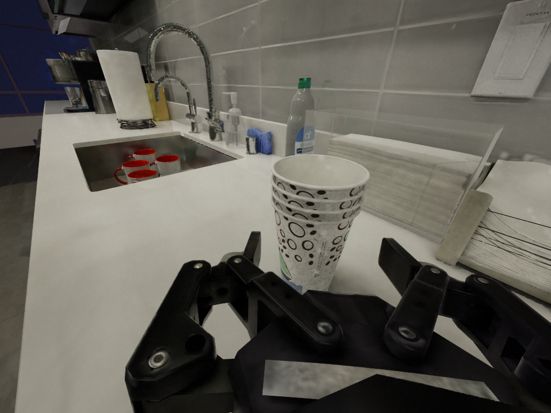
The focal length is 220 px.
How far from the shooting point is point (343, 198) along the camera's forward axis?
17.2cm

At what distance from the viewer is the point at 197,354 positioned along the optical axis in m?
0.06

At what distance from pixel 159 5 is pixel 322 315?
1515mm

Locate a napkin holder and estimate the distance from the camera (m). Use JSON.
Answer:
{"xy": [477, 202], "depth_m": 0.254}

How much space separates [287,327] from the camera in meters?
0.08

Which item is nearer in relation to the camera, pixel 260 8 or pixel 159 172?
pixel 260 8

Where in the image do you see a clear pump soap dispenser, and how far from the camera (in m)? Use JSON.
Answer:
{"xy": [233, 134], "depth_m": 0.771}

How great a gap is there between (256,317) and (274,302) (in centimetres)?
1.8

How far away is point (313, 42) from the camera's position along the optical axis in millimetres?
530

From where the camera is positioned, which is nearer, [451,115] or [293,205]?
[293,205]

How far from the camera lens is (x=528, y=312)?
0.277 ft

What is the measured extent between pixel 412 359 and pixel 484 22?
0.49 m

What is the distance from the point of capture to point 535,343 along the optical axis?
2.82 inches

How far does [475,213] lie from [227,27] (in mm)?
880

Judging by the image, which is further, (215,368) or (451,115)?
(451,115)

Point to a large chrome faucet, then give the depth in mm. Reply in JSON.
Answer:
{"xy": [182, 28], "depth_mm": 723}

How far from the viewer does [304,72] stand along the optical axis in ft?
1.89

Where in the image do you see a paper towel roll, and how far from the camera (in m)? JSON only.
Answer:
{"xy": [125, 71], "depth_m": 0.972}

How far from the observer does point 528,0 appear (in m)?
0.28

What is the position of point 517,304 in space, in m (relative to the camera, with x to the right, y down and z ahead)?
(0.099, 0.040, 0.089)

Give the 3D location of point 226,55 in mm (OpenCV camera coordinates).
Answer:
(-180, -553, 792)
